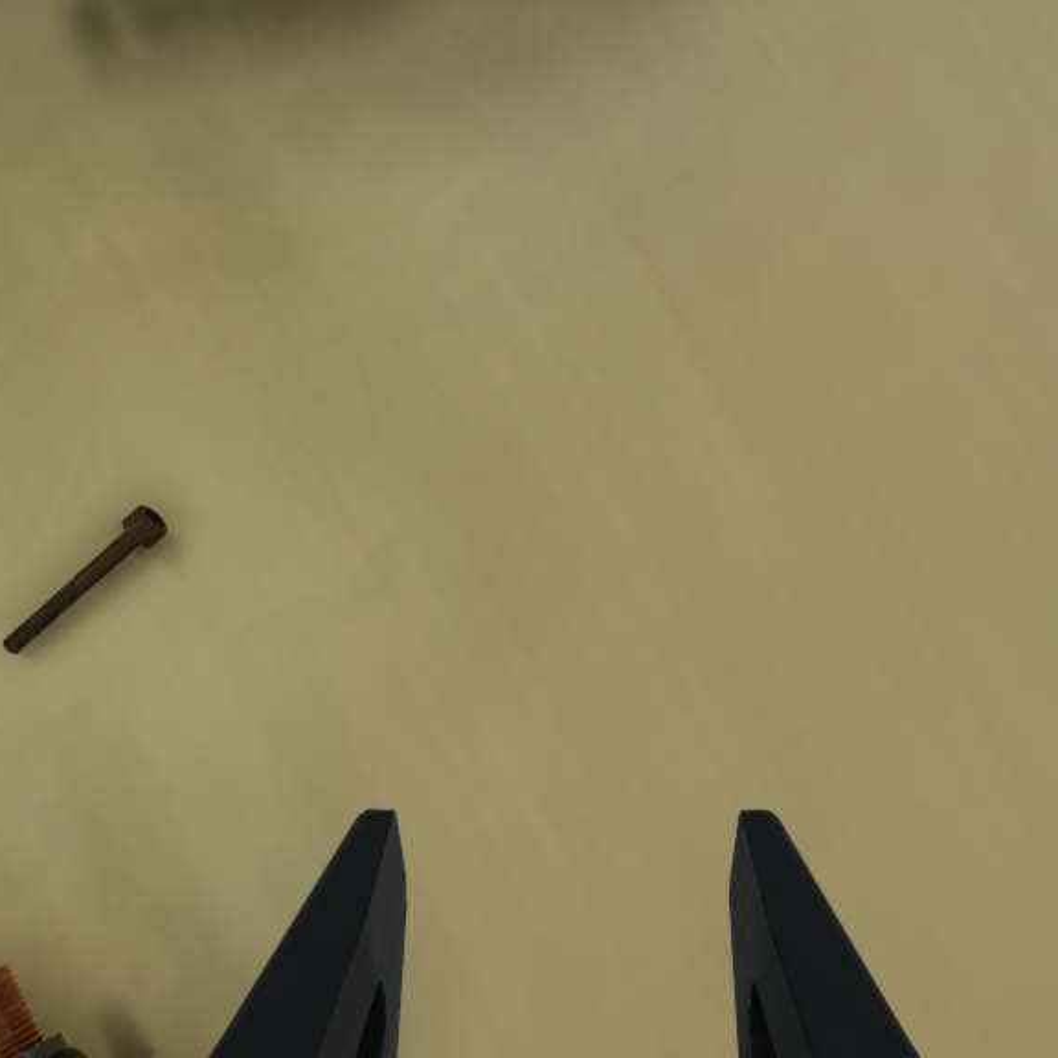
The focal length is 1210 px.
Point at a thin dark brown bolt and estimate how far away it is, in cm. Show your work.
Pixel: (151, 531)
Edges: (3, 647), (157, 515)
Size in the image = √((157 − 3)² + (647 − 515)²) = 203 px
True size ≈ 3.8 cm
Distance = focal length × true size ÷ size in the image = 1210 × 3.8 ÷ 203 = 22.7 cm
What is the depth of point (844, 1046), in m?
0.08
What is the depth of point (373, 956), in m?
0.10
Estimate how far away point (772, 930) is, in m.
0.10
